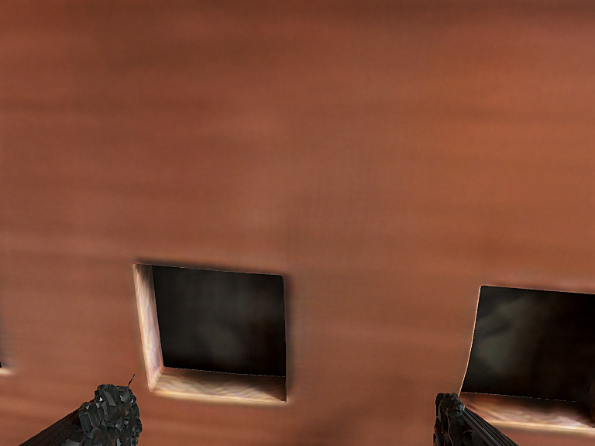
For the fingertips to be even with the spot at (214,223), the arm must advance 1.3 cm.
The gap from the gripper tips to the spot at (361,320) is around 2.5 cm.
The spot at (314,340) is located 1.7 cm from the end effector's fingertips.
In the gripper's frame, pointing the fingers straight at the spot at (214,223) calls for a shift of 1.4 cm left and 3.8 cm up.
